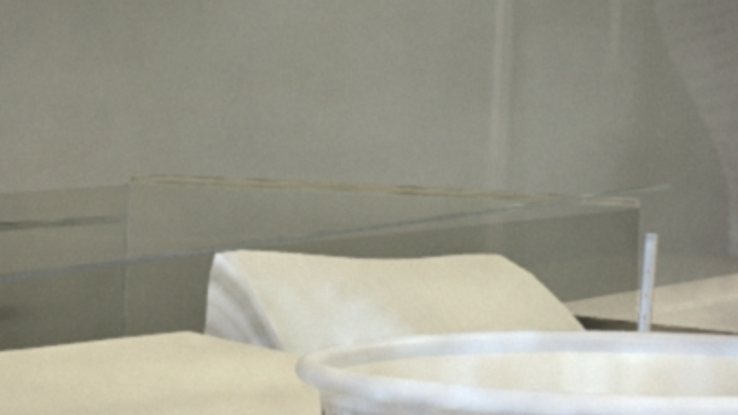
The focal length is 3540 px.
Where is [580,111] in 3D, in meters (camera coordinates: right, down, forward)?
(0.054, -0.024, 0.907)

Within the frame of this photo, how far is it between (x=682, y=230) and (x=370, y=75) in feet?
0.605

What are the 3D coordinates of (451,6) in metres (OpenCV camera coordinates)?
(0.019, -0.048, 0.841)

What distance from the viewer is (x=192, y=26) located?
0.740 meters

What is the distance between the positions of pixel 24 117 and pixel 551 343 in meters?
0.250

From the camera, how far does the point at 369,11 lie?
0.807 m

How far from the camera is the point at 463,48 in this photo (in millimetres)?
849

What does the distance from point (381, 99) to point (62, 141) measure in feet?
0.429

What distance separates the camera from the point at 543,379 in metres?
0.458

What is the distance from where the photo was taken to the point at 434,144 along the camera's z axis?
33.02 inches

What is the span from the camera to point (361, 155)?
80.8 cm

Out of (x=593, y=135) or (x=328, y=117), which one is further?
(x=593, y=135)

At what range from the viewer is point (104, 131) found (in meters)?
0.714

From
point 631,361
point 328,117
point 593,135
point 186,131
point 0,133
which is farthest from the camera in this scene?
point 593,135

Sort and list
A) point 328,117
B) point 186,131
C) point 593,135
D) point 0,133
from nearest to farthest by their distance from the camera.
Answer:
point 0,133
point 186,131
point 328,117
point 593,135

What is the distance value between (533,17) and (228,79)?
14.5 cm

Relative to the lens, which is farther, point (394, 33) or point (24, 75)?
point (394, 33)

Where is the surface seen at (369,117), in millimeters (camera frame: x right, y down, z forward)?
(0, -21, 810)

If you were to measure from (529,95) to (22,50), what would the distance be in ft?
0.728

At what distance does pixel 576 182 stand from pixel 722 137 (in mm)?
93

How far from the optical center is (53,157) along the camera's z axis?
0.698 meters

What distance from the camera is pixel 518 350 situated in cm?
45.7

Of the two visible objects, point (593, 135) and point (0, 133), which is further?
point (593, 135)
